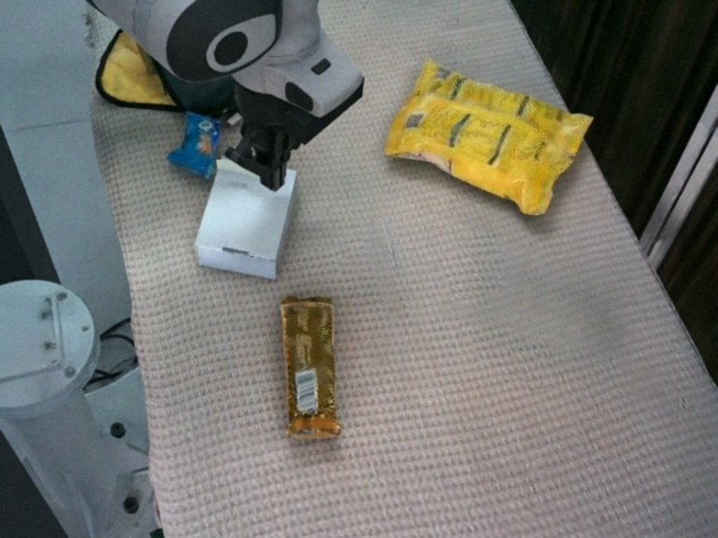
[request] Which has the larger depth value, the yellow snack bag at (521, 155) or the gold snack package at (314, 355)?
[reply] Depth comparison of the yellow snack bag at (521, 155) and the gold snack package at (314, 355): the farther is the yellow snack bag.
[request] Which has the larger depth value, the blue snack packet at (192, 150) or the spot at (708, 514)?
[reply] Depth comparison of the blue snack packet at (192, 150) and the spot at (708, 514): the farther is the blue snack packet at (192, 150).
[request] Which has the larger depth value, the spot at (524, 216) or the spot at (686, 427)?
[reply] Depth comparison of the spot at (524, 216) and the spot at (686, 427): the farther is the spot at (524, 216).
